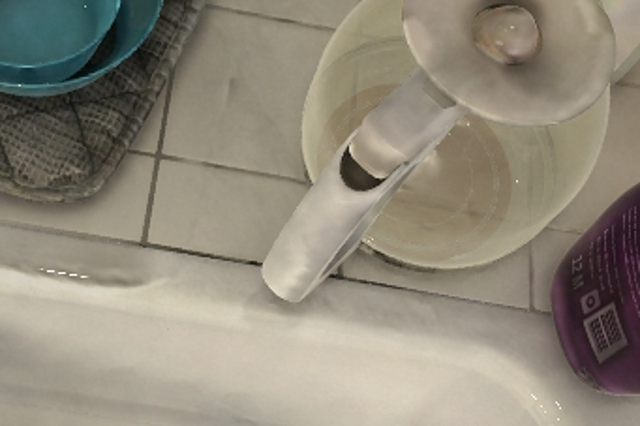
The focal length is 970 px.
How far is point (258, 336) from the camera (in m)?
0.539
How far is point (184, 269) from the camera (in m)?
0.527
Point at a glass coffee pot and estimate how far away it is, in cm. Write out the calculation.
Pixel: (434, 147)
Endpoints: (306, 95), (592, 170)
Size in pixels = √((592 − 306)² + (170 − 95)²) = 296 px
Actual size ≈ 14.6 cm
Depth = focal length × actual size / size in pixels = 970 × 14.6 / 296 = 47.8 cm
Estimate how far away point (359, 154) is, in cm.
41.4
